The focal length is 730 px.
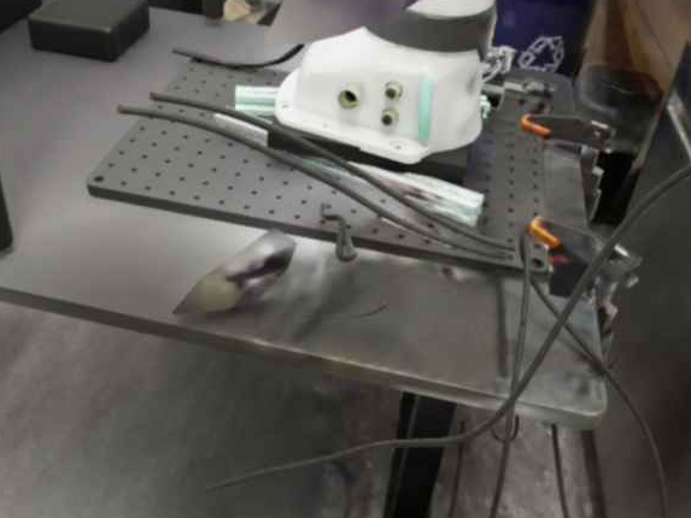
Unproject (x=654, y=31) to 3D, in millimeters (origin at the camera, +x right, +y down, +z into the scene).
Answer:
(604, -445, 1397)

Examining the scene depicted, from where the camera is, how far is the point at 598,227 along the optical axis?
6.863ft

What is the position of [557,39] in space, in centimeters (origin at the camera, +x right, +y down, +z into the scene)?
(61.6, -63.8, 207.0)

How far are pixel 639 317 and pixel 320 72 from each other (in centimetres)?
76.1

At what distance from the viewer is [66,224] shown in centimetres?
68.8

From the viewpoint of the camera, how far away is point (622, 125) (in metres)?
1.84

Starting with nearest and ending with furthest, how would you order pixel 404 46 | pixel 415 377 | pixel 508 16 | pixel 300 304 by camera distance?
1. pixel 415 377
2. pixel 300 304
3. pixel 404 46
4. pixel 508 16

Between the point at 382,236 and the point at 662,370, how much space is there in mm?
612

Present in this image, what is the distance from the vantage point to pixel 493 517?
23.81 inches

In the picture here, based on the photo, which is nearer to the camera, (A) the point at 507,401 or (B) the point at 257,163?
(A) the point at 507,401

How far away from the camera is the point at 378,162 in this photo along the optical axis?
0.73 meters

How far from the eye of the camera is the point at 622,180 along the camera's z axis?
198.1 cm

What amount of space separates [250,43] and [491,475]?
94.1 cm

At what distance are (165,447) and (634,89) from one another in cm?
135.9

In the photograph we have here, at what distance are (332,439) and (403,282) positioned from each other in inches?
34.79

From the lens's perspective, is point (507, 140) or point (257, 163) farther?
point (507, 140)

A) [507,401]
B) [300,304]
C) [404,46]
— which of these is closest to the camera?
[507,401]

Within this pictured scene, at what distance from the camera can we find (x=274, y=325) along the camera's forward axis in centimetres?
61.5

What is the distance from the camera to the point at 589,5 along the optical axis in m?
2.03

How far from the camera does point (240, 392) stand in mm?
1545

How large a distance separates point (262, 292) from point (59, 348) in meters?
1.12

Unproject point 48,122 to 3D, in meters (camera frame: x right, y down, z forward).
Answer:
(-0.337, -0.156, 0.818)

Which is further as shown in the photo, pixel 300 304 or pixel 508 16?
pixel 508 16
